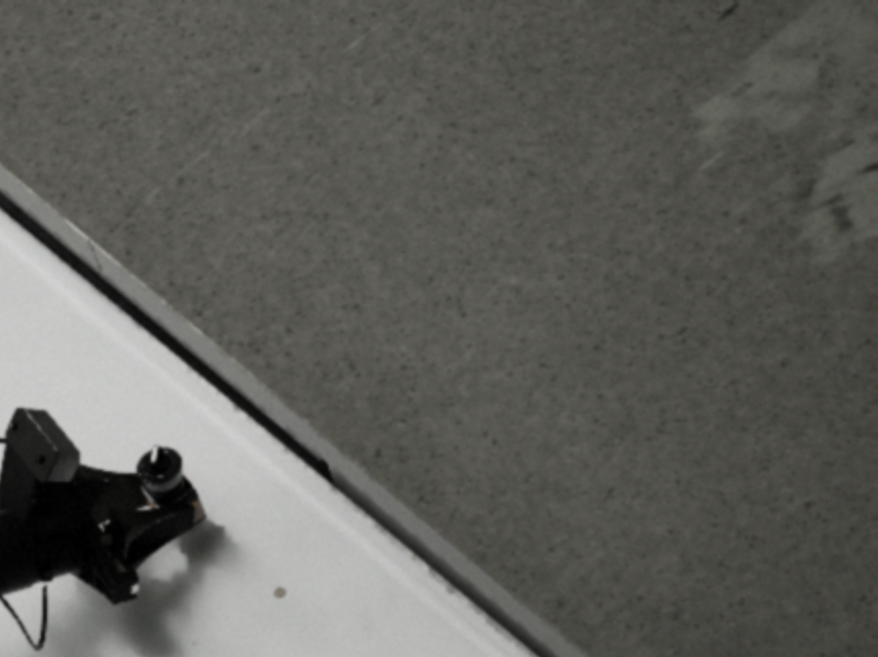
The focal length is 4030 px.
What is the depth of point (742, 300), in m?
2.790
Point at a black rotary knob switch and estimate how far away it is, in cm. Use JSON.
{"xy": [158, 488], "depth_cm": 282.7}
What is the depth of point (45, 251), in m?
3.096
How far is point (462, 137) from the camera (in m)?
2.947
